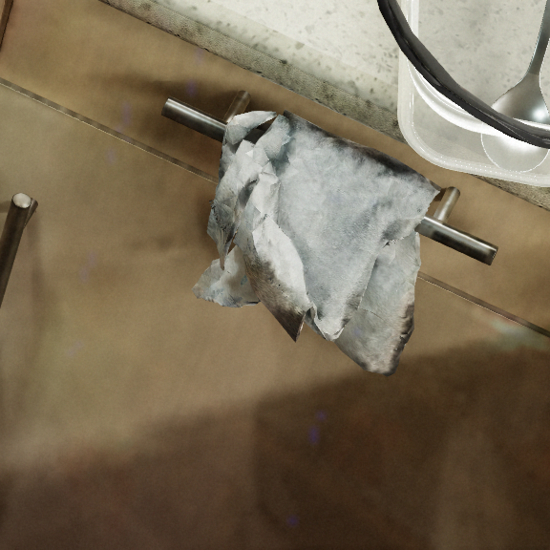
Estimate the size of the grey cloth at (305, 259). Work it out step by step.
True size: about 11.4 cm
Edges: (278, 322), (356, 143)
Size in the image = sqrt((356 - 278)^2 + (322 - 143)^2) = 195 px
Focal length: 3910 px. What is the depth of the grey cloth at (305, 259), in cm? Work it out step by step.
Depth = focal length * true size / size in the image = 3910 * 11.4 / 195 = 228.6 cm
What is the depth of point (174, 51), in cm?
223.7
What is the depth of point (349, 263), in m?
2.221
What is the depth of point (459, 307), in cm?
229.8
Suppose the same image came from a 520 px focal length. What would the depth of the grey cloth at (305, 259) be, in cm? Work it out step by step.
Depth = focal length * true size / size in the image = 520 * 11.4 / 195 = 30.4 cm
